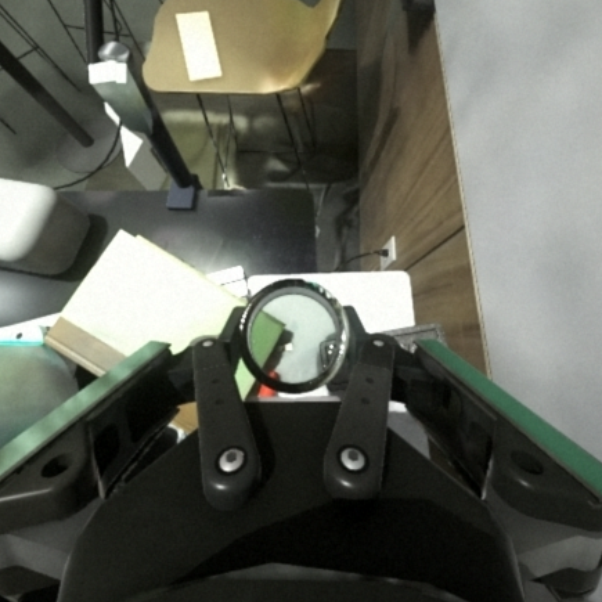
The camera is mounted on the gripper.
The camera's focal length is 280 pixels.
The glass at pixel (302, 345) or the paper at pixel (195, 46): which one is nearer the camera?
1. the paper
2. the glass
2
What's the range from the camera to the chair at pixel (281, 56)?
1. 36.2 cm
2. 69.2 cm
2
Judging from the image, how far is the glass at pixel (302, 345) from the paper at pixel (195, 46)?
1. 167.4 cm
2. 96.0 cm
2
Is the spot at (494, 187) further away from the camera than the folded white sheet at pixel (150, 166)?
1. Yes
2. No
2
